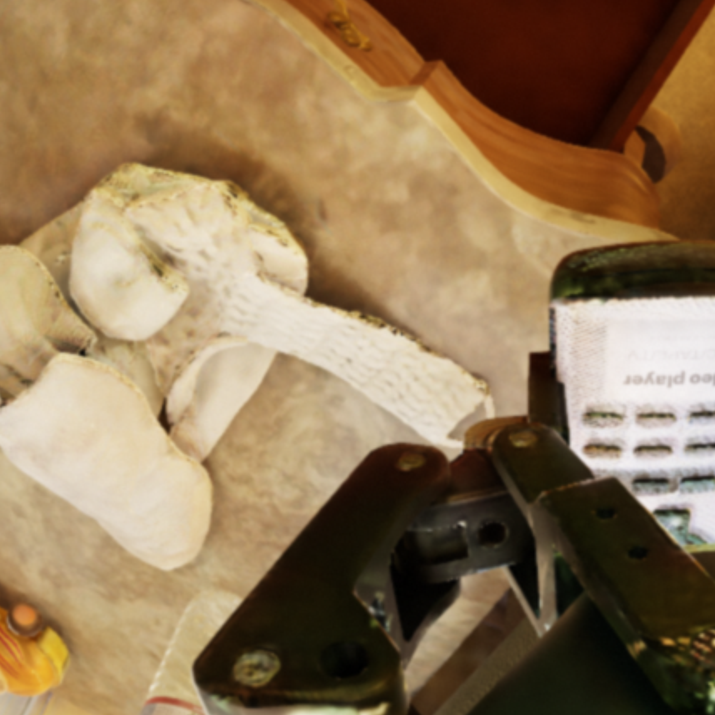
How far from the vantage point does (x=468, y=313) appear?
346 millimetres

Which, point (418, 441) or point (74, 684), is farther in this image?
point (74, 684)

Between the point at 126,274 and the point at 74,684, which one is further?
the point at 74,684

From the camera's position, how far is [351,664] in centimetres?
8.2

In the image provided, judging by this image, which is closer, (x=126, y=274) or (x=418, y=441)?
(x=126, y=274)

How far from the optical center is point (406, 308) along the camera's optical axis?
0.353 m

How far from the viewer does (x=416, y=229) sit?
331 mm

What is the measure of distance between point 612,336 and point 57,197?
1.064 feet

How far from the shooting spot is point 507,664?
40.8 centimetres

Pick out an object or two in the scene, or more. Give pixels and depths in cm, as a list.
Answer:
- orange toy car (14, 642): 55.1 cm

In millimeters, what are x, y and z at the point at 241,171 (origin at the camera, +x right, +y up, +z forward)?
(-55, 83, 338)

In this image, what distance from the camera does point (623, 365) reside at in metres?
0.134

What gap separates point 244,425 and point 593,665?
0.351 m

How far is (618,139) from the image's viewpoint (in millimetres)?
433

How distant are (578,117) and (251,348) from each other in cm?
29.2

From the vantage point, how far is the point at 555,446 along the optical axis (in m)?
0.115

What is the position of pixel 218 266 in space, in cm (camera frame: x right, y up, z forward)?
(-6.4, 4.0, 33.9)

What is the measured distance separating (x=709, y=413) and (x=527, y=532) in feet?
0.157
